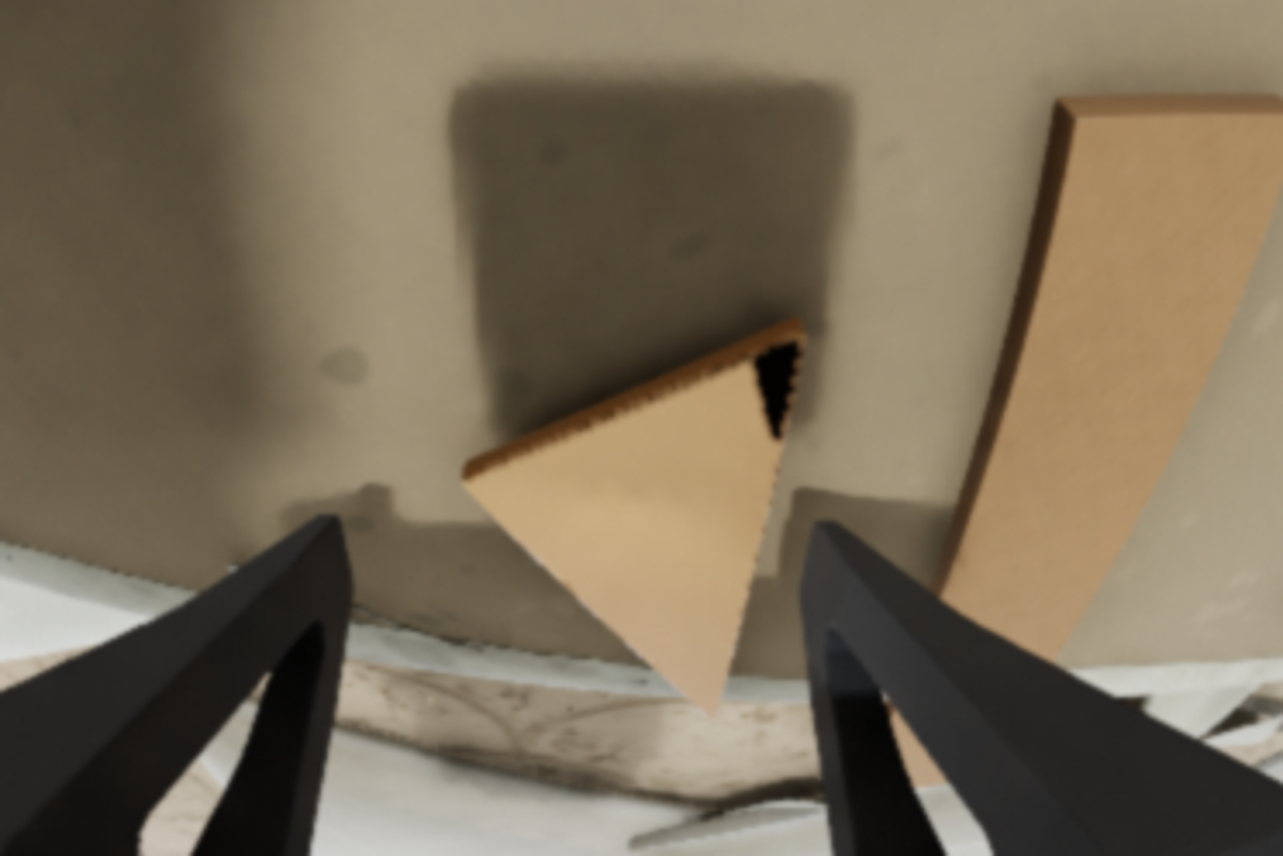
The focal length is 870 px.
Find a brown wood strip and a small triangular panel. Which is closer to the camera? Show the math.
Brown wood strip: at (1119, 295), depth ≈ 9.9 cm
Small triangular panel: at (667, 460), depth ≈ 12.2 cm
Comparison: 9.9 < 12.2
Answer: brown wood strip
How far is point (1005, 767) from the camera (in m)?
0.055
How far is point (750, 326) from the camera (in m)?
0.112
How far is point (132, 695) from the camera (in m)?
0.061
